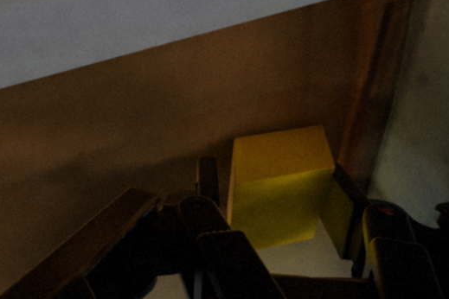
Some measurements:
> Could you estimate how far point x=307, y=117 is from the fingertips of the gripper? (in cm) Roughly is fine.
3 cm.
> lateral/vertical alignment correction for point x=326, y=89
(in cm) Roughly is fine.
2 cm to the right, 4 cm up.
> Estimate the gripper-frame move that brings the fingertips to point x=343, y=155. (in cm) Roughly is fine.
4 cm to the right, 0 cm up, 2 cm forward.
> Depth reading at point x=326, y=89? (in cm) Roughly is fine.
16 cm.
